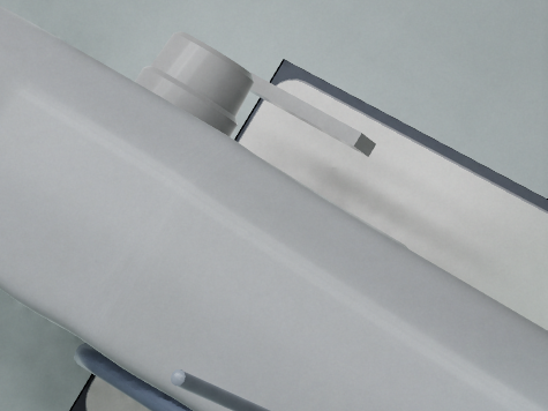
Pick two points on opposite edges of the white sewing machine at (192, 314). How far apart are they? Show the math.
Real span ≈ 8.5 cm
Edges: (139, 402), (281, 169)
Span in pixels = √((281 - 139)² + (402 - 169)²) = 273 px
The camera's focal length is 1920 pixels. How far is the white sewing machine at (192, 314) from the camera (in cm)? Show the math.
Distance from the camera = focal length × real span / span in pixels = 1920 × 8.5 / 273 = 59.8 cm
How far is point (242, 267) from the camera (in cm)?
58.6
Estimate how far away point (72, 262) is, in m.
0.618
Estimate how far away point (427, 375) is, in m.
0.545
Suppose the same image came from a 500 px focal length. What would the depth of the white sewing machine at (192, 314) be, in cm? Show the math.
Distance from the camera = focal length × real span / span in pixels = 500 × 8.5 / 273 = 15.6 cm
